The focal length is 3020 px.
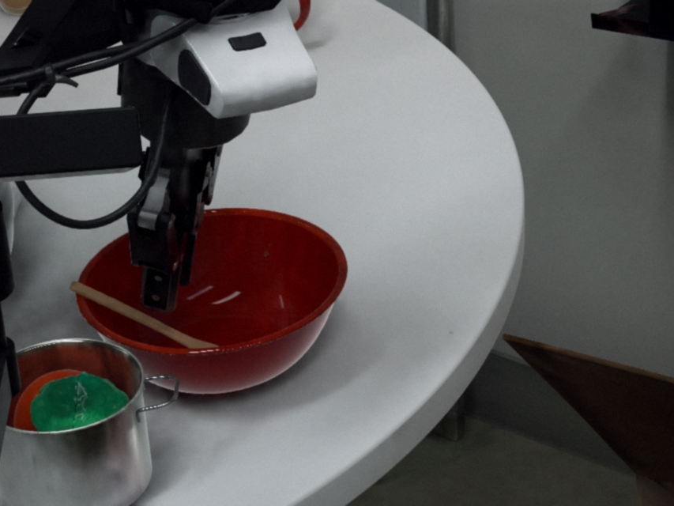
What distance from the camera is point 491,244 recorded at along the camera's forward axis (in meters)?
1.913

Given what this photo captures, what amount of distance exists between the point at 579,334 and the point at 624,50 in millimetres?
323

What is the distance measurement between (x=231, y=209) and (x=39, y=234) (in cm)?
16.7

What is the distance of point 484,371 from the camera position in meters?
2.939

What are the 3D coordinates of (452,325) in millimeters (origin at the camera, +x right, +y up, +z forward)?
(70, -44, 1839)

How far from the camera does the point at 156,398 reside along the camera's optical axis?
5.907 feet

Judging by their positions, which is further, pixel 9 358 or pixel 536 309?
pixel 536 309

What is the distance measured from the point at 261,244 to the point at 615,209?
914 mm

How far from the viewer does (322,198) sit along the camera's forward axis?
1.981m

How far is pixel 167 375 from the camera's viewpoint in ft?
5.625

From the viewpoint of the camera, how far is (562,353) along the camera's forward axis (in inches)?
59.64

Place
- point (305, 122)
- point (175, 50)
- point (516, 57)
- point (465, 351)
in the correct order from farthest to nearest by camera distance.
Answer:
point (516, 57)
point (305, 122)
point (465, 351)
point (175, 50)

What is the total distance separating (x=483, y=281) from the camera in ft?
6.158

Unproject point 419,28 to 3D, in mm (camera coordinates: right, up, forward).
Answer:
(60, 161, 2170)

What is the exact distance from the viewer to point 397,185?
1986mm

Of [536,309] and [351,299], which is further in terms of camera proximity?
[536,309]

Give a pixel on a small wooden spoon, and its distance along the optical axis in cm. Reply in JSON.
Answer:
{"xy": [172, 334], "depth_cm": 179.8}

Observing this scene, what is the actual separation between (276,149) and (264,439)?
337mm
